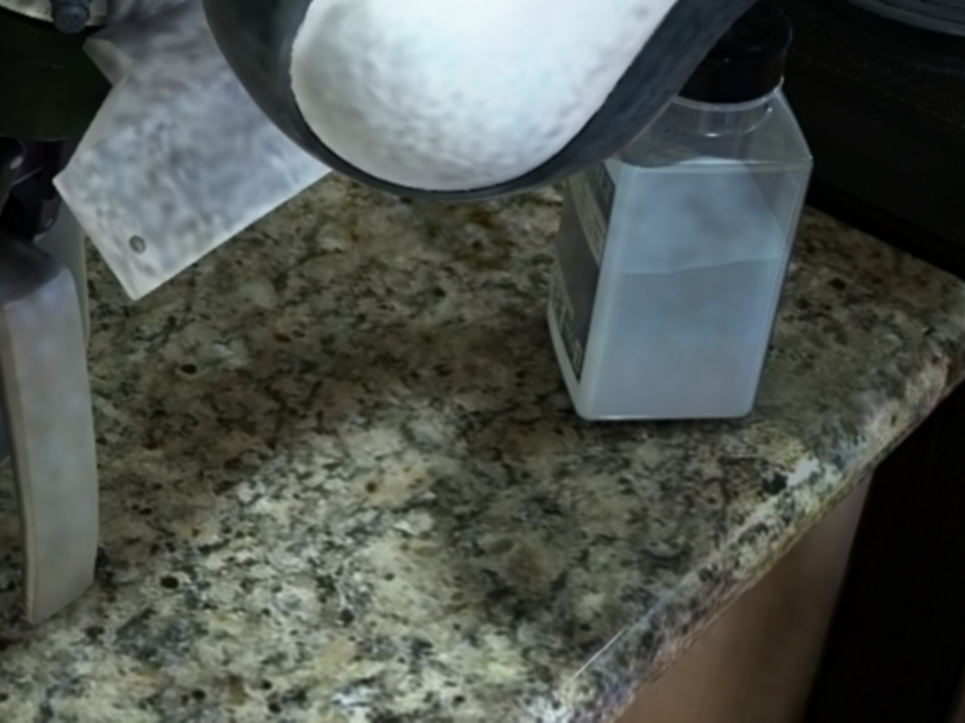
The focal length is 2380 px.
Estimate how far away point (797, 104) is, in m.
1.055
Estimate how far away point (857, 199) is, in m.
1.055
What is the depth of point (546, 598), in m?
0.869
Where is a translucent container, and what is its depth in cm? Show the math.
Position in the image: (643, 308)
Edge pixels: (559, 227), (789, 266)
Size in pixels = sqrt((789 - 559)^2 + (266 - 227)^2) = 233 px
Actual size: about 9.5 cm
Distance = focal length * actual size / size in pixels = 2380 * 9.5 / 233 = 97.0 cm
